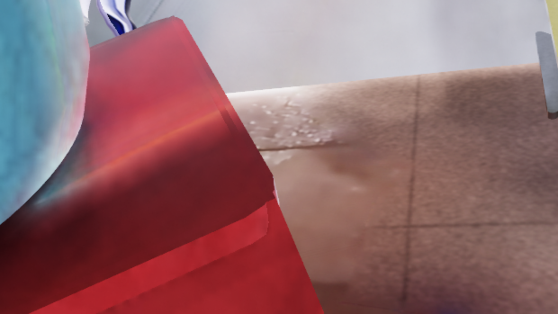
| point (x=219, y=255) observed depth (cm) | 30.4 |
| 3D dist point (x=208, y=133) to point (x=219, y=255) (cm) | 8.8 |
| point (x=240, y=250) camera range (cm) | 31.0 |
| camera range to point (x=88, y=288) (cm) | 28.6 |
| dist point (x=103, y=189) to point (x=88, y=79) (cm) | 15.3 |
